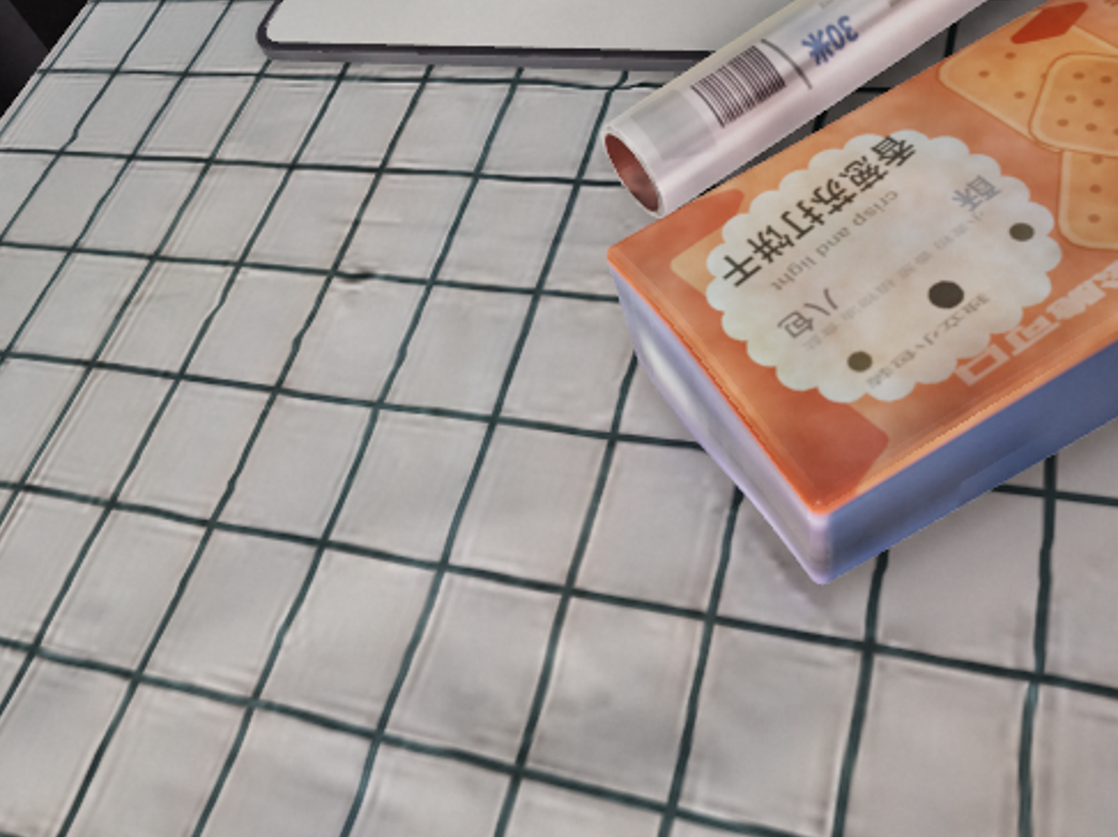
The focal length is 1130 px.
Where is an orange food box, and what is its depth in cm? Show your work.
Pixel: (1103, 164)
Edge pixels: (924, 71), (1117, 415)
Span in the image = sqrt((1117 - 924)^2 + (415 - 71)^2) = 394 px
Real span: about 10.2 cm
Distance from the camera = focal length * real span / span in the image = 1130 * 10.2 / 394 = 29.3 cm
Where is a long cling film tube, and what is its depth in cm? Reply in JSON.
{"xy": [764, 100], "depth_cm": 35.0}
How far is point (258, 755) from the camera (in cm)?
29.4
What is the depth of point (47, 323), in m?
0.407
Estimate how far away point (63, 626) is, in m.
0.330
